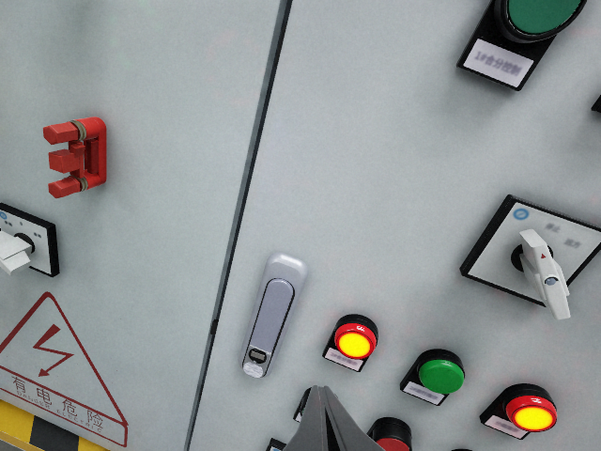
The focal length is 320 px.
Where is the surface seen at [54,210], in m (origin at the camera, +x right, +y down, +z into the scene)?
(-0.186, -0.011, 0.245)

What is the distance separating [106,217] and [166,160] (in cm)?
7.4

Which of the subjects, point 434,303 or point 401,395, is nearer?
point 434,303

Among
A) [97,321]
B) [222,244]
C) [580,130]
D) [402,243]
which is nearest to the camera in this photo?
[580,130]

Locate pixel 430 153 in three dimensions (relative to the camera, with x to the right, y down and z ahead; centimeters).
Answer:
(6.7, -3.7, 16.6)

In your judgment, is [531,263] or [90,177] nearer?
[531,263]

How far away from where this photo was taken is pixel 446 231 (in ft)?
0.591

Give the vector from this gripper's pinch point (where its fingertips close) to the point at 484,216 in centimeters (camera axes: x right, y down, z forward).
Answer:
(9.1, -6.5, 5.8)

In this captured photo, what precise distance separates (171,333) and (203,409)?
0.301 feet

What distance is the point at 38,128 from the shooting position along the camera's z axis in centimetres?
21.7

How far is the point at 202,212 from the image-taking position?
0.214 m

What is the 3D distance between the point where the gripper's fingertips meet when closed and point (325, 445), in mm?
48

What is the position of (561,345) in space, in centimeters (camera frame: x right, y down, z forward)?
(15.5, 7.1, 19.2)

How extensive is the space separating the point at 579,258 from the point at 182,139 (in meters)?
0.226

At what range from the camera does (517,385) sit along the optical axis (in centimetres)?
20.9

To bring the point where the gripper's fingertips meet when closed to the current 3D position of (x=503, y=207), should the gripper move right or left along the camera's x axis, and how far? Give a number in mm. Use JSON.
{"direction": "right", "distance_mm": 96}

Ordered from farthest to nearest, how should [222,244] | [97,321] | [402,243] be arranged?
[97,321] → [222,244] → [402,243]

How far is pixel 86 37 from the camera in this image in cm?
18.3

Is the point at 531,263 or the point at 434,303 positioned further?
the point at 434,303

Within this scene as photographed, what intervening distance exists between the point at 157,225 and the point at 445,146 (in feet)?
0.624

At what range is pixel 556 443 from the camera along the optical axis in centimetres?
22.3

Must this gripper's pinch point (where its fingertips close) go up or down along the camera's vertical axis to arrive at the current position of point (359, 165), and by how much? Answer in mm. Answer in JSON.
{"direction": "up", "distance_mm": 92}

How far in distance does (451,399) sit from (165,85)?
278mm

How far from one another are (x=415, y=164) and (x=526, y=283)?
0.089m

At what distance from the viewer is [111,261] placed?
253 millimetres

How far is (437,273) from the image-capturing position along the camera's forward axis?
0.192 m

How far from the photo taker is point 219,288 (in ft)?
0.792
